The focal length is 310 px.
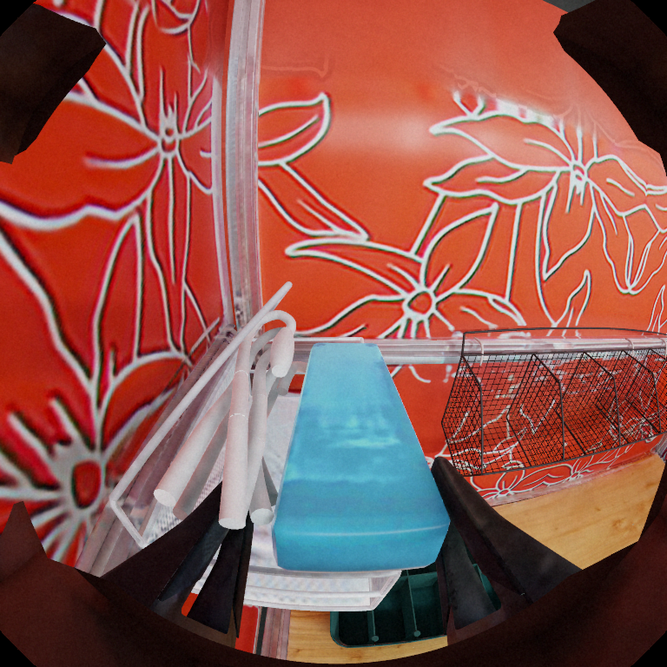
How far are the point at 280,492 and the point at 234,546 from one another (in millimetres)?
25

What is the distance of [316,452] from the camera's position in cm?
10.2

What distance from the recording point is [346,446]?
0.345ft

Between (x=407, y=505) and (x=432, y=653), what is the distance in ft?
0.256

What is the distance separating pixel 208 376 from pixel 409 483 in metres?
0.102

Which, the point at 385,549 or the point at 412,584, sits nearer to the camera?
the point at 385,549

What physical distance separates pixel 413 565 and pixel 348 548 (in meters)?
0.023

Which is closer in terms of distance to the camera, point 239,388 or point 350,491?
point 350,491

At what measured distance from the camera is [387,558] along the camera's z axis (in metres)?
0.071

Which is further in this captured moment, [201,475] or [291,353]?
[291,353]

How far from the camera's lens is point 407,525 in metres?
0.071

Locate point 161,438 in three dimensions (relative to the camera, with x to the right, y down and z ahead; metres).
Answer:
(-0.077, 0.047, 0.117)

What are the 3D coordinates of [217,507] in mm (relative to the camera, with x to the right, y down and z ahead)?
(-31, 46, 69)

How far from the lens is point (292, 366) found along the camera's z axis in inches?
8.41

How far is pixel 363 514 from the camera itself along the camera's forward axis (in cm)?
7.4

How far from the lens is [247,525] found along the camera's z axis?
85 millimetres

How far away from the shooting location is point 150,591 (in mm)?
37
